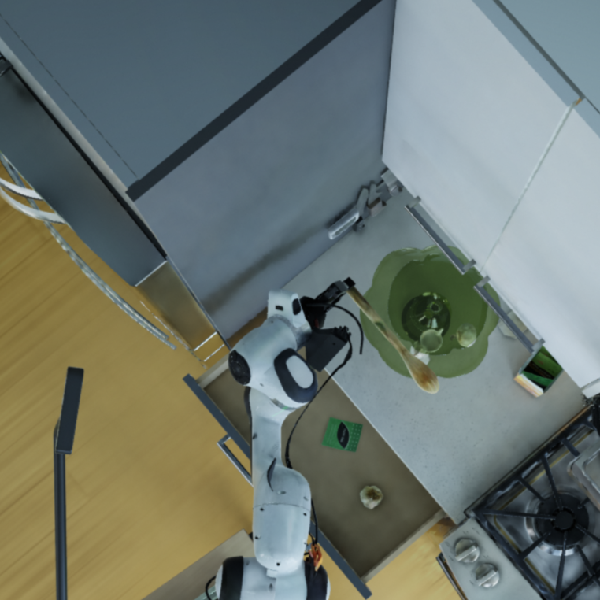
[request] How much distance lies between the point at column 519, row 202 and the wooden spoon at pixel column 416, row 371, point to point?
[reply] 0.79 metres
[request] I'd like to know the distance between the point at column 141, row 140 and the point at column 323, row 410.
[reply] 1.58 metres
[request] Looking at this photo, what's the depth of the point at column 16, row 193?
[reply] 2.93 metres
